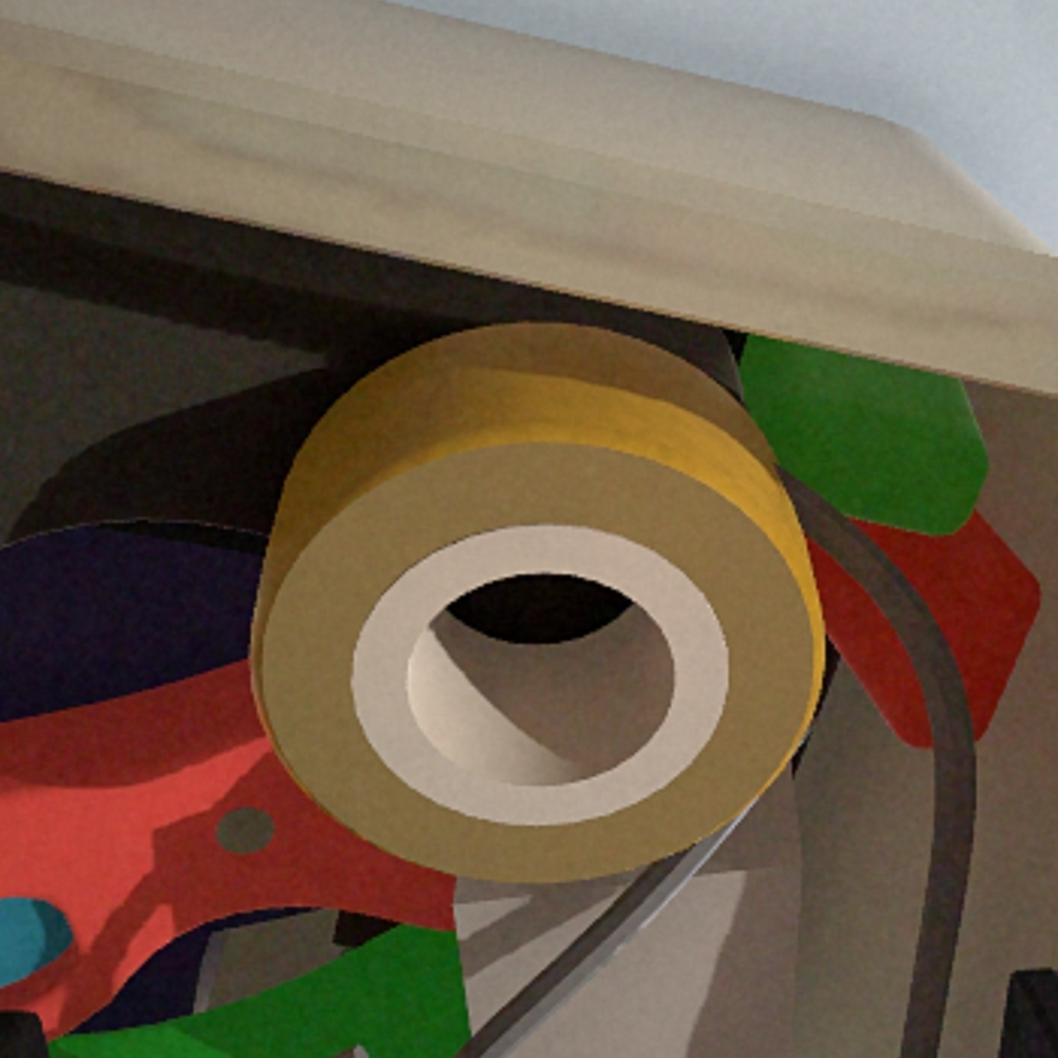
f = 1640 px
To fit around the yellow tape roll at (736,633), the fingers should spread 4.1 centimetres.
The camera's distance to the yellow tape roll at (736,633) comes out to 12.2 centimetres.
